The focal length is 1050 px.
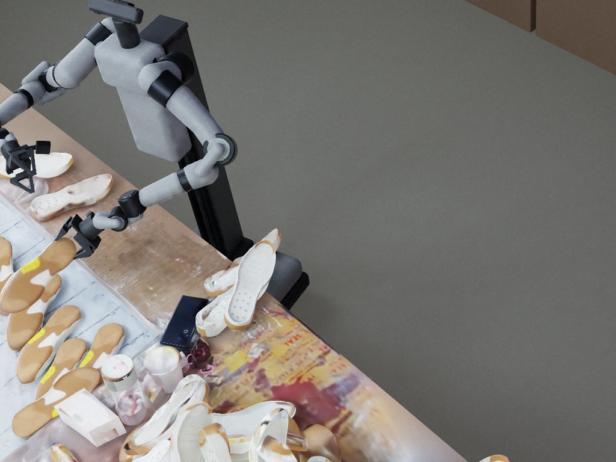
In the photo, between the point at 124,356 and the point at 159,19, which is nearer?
the point at 124,356

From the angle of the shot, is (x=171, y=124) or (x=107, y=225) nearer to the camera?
(x=107, y=225)

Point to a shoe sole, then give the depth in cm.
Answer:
(24,287), 285.7 cm

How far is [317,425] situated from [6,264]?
1.22 metres

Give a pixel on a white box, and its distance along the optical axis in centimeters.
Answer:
(83, 406), 265.1 centimeters

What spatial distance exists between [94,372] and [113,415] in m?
0.24

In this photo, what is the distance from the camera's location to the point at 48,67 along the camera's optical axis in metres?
3.29

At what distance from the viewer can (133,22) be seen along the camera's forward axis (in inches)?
111.85

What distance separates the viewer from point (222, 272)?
9.710ft

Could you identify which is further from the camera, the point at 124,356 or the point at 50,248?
the point at 50,248

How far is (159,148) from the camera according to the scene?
3.20m

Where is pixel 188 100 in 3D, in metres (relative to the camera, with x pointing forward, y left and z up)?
(2.818, 0.321, 0.350)

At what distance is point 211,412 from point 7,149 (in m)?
1.15

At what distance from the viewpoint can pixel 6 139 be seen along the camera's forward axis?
120.93 inches

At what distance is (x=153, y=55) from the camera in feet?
9.64

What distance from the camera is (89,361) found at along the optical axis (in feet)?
9.44

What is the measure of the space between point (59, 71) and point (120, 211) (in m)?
0.48

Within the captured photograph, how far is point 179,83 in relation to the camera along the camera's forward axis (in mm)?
2824

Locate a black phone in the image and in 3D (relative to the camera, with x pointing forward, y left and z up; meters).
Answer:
(184,333), at (2.849, 0.336, -0.278)

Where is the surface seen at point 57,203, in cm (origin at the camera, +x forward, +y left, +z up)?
(327.8, 78.3, 8.5)

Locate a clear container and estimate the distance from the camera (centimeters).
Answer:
(133, 396), 262.6 centimeters
